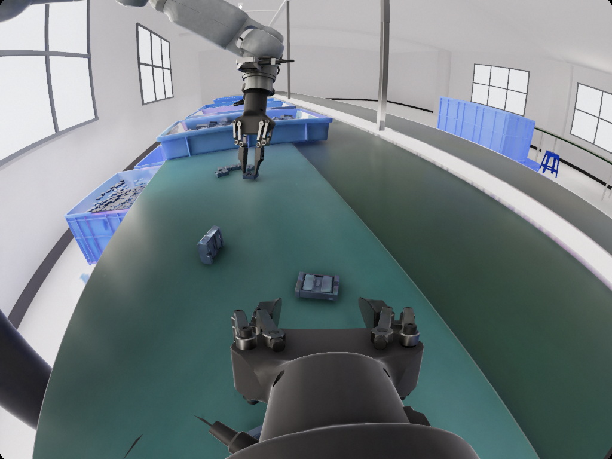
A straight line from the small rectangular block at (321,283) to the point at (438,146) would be 883 mm long.
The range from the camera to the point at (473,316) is 246 mm.
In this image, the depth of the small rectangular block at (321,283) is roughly 276 mm.
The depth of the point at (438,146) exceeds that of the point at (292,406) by 835 mm.
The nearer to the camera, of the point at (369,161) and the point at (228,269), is the point at (228,269).
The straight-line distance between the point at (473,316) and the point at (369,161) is 553 mm.
